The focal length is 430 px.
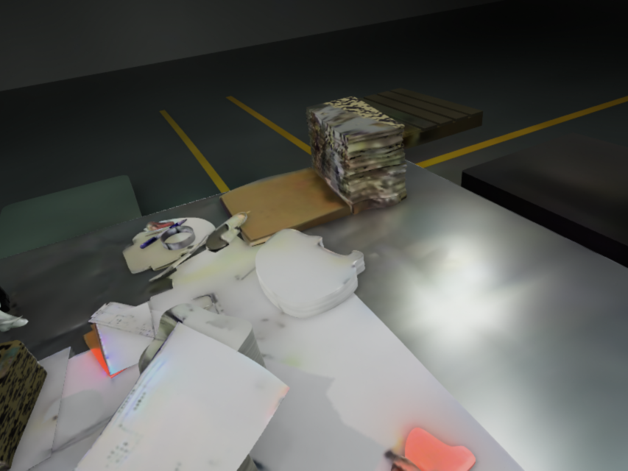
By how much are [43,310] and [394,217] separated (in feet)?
2.693

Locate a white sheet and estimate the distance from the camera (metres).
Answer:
(126, 352), 0.788 metres

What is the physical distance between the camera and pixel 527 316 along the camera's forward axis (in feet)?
2.484

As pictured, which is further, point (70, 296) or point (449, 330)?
point (70, 296)

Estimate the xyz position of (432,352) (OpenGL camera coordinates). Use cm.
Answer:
(19.6, -19.3, -71.4)

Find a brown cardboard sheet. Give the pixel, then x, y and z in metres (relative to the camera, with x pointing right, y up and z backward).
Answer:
[293, 205], at (-0.055, 0.080, -1.169)

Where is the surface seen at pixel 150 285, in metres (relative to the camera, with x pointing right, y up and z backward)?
(-0.360, -0.110, -0.966)

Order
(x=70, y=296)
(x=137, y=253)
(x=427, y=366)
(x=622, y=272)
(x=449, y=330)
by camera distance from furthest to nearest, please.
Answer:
(x=137, y=253) > (x=70, y=296) > (x=622, y=272) > (x=449, y=330) > (x=427, y=366)

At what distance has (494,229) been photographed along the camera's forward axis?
1000 millimetres

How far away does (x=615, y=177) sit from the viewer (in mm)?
1184

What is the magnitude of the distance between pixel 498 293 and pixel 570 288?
0.131 metres

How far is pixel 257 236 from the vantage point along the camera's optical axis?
1065 millimetres

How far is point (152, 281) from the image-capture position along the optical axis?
969 millimetres

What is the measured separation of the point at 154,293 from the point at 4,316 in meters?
0.296

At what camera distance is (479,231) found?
0.999m

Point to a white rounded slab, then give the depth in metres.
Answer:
(315, 271), 0.877 metres

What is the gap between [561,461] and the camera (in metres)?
0.541

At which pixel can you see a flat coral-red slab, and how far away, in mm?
(436, 452), 563 mm

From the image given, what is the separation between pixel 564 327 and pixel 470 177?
0.663 metres

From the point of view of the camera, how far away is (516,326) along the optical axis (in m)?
0.740

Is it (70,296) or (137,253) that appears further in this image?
(137,253)
